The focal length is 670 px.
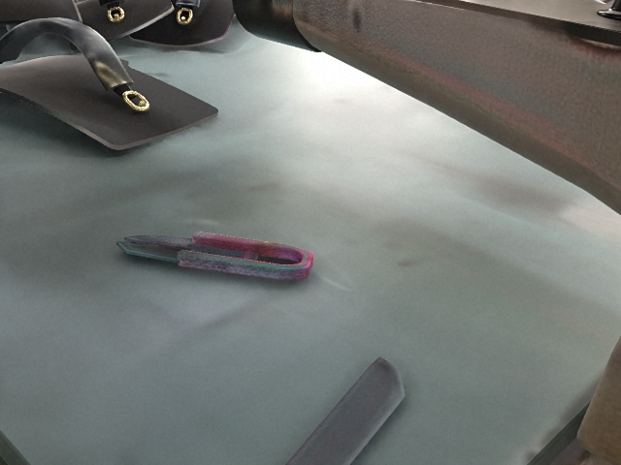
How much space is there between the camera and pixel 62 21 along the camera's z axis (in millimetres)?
541

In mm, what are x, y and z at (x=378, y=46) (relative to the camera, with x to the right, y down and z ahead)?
(33, -90, 323)

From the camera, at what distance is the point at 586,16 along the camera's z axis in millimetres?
266

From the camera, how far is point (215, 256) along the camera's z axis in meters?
0.344

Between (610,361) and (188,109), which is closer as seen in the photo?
(610,361)

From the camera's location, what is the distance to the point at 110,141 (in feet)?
1.554

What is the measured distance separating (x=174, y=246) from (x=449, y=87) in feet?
0.540

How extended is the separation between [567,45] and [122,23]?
610 millimetres

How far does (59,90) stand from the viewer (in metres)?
0.531

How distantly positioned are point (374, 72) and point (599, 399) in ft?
0.612

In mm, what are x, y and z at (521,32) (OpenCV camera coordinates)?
(85, -81, 271)

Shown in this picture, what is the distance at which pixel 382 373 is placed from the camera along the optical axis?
0.275m

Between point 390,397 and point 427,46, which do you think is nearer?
point 390,397

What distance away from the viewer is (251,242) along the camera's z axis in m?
0.358

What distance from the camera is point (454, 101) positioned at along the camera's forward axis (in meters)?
0.306

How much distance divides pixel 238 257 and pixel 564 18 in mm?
191

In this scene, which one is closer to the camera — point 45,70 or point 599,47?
point 599,47
